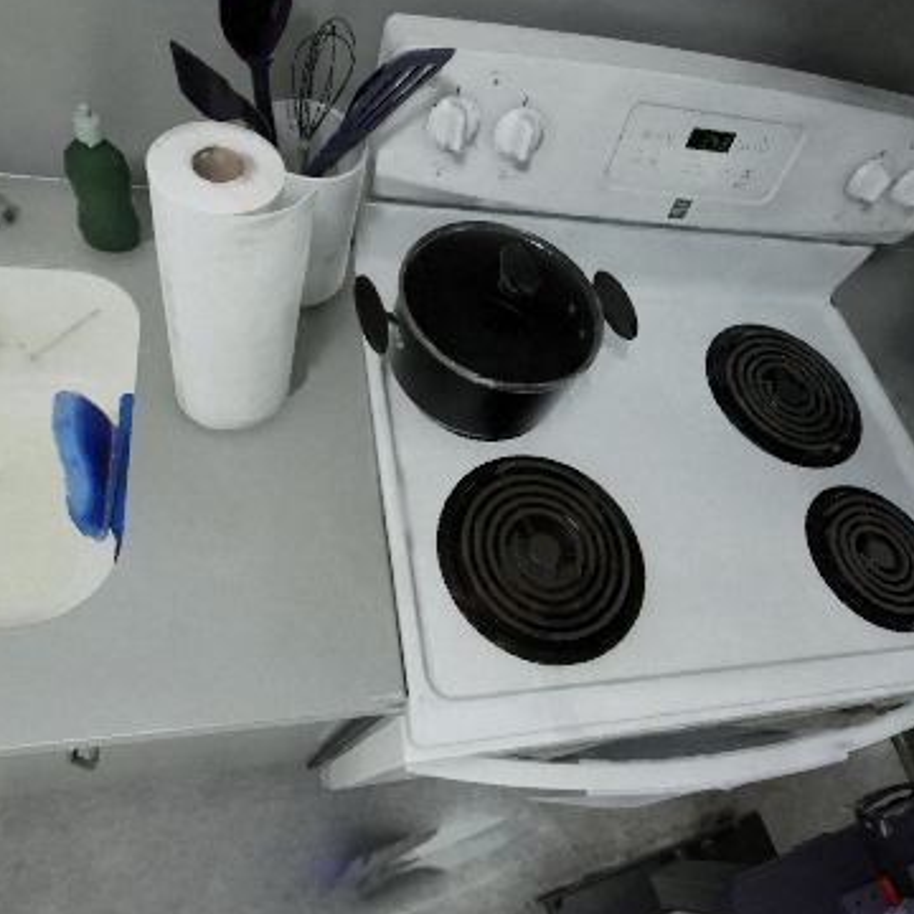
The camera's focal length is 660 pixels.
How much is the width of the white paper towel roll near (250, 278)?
Probably around 114 millimeters.
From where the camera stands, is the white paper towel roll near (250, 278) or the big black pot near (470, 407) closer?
The white paper towel roll is closer to the camera.
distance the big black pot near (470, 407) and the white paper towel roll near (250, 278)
They're about 273 millimeters apart.
